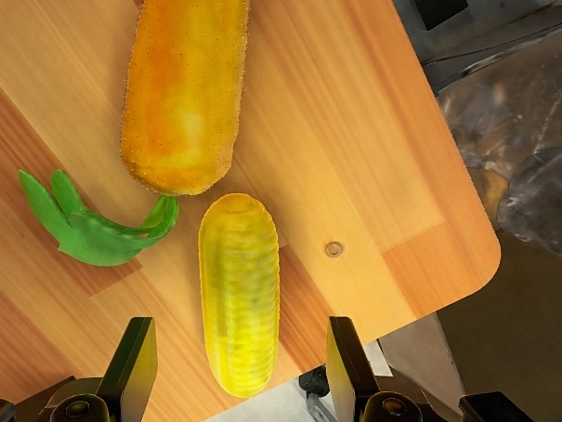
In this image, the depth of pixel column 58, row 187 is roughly 131 millimetres.
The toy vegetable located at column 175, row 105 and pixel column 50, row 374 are 156 millimetres apart.
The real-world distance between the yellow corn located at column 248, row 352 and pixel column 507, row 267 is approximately 702 millimetres.
